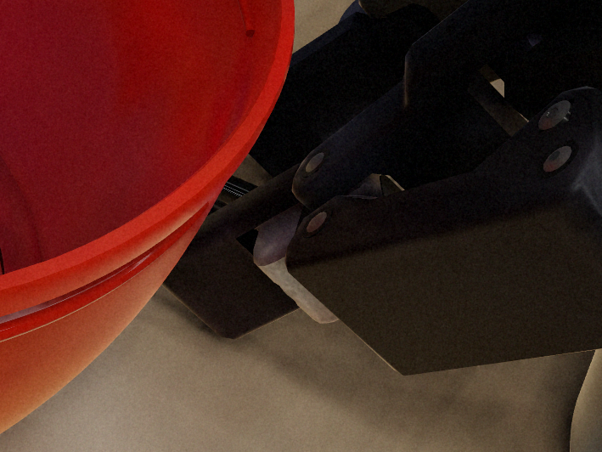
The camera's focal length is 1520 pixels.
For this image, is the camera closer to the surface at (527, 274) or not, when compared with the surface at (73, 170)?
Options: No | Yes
Yes
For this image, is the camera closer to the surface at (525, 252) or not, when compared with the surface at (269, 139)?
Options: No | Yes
Yes
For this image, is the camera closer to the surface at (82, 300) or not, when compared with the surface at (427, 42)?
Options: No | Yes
Yes
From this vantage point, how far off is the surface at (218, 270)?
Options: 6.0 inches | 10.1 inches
10.1 inches
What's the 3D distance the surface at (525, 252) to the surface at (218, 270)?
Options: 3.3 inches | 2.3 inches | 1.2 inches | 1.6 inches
3.3 inches
